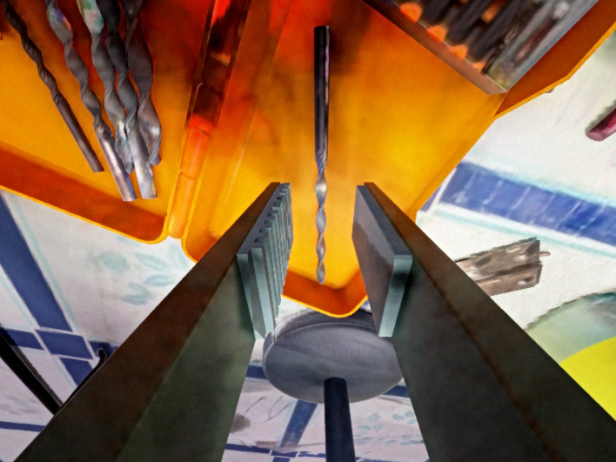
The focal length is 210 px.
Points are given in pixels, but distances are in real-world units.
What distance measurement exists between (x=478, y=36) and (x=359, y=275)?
116mm

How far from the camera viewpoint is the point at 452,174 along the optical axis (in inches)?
4.20

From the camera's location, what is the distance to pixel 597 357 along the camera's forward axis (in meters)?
0.120

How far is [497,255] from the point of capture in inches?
4.89

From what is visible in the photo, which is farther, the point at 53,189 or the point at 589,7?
the point at 53,189

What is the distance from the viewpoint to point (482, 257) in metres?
0.126

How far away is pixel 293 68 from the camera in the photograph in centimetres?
8.8

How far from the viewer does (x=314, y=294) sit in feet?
0.430

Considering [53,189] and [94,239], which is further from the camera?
[94,239]

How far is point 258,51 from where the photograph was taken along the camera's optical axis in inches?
3.18

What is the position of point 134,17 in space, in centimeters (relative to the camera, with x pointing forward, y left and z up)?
(7.8, 6.1, 7.6)

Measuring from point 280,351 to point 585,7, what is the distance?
0.218 metres

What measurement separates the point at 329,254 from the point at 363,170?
0.179ft

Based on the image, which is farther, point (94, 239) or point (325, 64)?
point (94, 239)

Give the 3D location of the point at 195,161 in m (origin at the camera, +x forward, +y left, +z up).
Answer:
(0.085, 0.044, 0.027)

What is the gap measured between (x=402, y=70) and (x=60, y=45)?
0.457 ft

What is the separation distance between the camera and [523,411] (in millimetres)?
16

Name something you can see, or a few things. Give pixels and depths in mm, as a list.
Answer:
- black drill cord [18,365]: 204 mm
